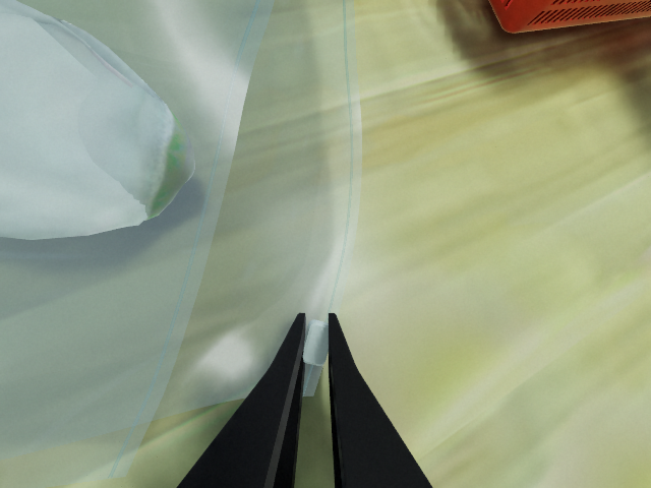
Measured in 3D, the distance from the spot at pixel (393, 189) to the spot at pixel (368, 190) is 18 millimeters.
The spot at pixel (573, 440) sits 147 millimeters from the camera.
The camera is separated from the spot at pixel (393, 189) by 156 millimeters.
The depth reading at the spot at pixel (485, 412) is 141 millimeters.
